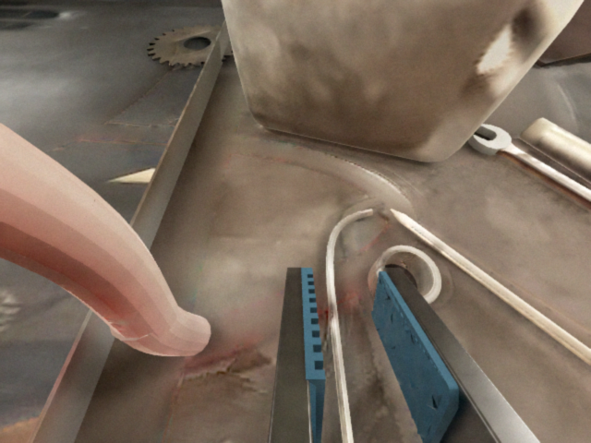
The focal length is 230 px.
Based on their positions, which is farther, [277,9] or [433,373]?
[277,9]

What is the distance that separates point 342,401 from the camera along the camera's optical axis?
8.4cm

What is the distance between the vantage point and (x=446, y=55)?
10.8 centimetres

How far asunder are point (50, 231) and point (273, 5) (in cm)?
13.5

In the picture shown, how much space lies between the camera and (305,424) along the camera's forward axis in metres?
0.04

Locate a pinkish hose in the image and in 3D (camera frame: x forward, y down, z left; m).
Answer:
(102,275), at (0.046, 0.011, 0.038)

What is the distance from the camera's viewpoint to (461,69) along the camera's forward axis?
11.1cm

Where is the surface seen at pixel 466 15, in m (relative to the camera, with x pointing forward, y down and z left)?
(0.095, -0.086, -0.072)

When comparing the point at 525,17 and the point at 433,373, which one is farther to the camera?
the point at 525,17

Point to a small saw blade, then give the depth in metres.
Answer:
(166, 48), 0.249 metres

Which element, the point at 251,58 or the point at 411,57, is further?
the point at 251,58

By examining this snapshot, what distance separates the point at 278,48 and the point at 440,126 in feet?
0.34

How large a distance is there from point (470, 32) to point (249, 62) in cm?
11.3

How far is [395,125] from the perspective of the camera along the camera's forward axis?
14.5 centimetres

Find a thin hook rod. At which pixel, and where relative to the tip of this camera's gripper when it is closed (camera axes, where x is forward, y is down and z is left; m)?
(331,308), offset (0.019, 0.013, 0.001)

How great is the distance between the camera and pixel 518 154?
17.0 cm

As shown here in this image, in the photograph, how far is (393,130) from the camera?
14.8 cm

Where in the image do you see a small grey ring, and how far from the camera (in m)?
(421, 267), 0.118 m

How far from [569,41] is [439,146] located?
0.926 feet

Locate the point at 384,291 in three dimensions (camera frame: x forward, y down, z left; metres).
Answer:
(0.077, 0.023, -0.030)

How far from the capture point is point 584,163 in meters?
0.16
